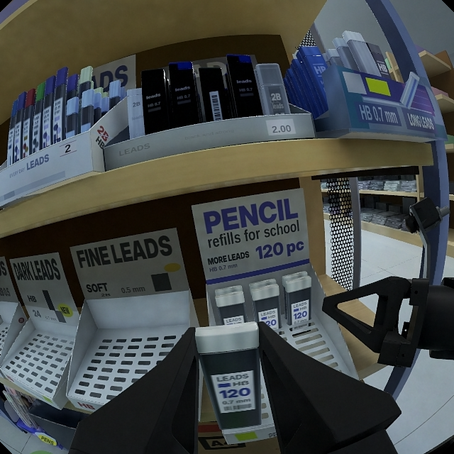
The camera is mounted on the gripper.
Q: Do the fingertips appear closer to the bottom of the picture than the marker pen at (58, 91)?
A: yes
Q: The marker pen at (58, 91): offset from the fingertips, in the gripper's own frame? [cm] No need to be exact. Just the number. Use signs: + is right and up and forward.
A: [-15, 16, 9]
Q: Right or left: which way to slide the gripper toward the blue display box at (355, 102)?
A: right
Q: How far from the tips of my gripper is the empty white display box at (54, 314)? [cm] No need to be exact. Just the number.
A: 35
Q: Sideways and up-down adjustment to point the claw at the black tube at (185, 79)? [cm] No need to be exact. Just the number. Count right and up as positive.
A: [-3, 15]
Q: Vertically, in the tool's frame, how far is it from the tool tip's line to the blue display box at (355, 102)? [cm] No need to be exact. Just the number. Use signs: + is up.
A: 13
